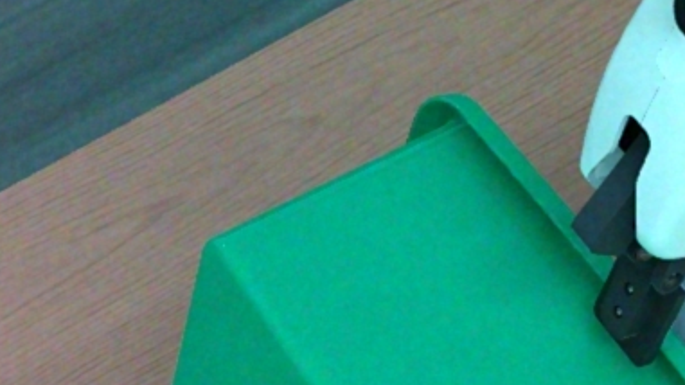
Is the distance from the camera to the surface at (286, 213) greater than the distance to the surface at (655, 137)? Answer yes or no. Yes
Estimate the distance from the camera to the surface at (54, 87). Say it as you would aloud. Two hundred thirty-three centimetres
Could you estimate how far the surface at (148, 373) is from the camera? Say it as you would aloud. One hundred twenty-two centimetres
Tell me the distance from the camera to the surface at (150, 83). Say it as you would aloud. Two hundred thirty-two centimetres
